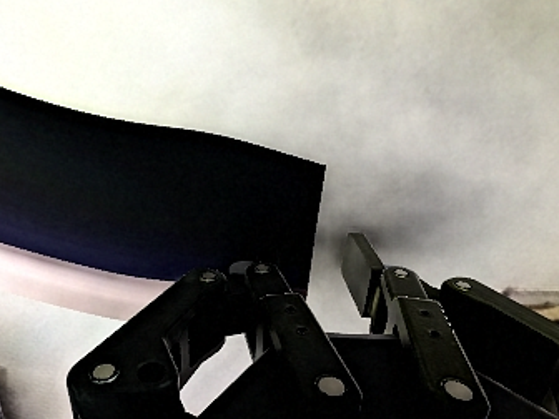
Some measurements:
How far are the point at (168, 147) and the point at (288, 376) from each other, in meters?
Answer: about 0.11 m
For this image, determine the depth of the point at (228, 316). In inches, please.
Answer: about 5 in
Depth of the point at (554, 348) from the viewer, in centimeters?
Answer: about 10 cm
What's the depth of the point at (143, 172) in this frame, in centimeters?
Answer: about 15 cm
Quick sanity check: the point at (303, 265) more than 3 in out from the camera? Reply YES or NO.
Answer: YES
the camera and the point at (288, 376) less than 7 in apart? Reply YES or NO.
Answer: YES
